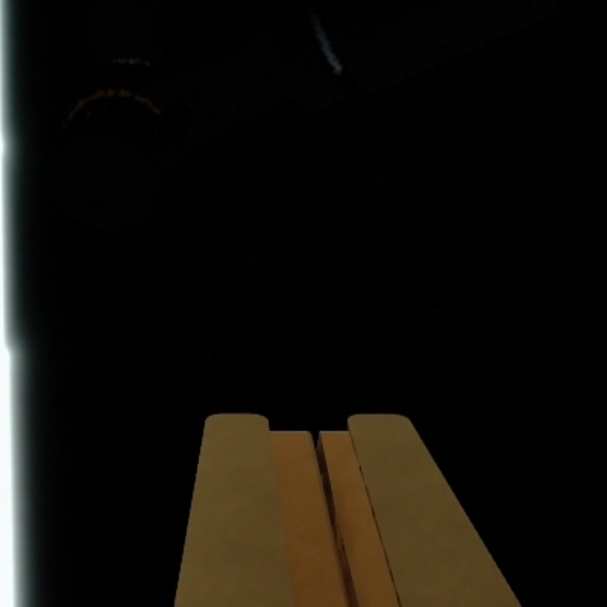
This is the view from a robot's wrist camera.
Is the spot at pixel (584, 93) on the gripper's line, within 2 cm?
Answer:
nope
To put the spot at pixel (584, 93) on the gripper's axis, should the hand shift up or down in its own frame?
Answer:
up
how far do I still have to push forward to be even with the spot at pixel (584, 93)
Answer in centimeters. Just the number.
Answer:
5.6
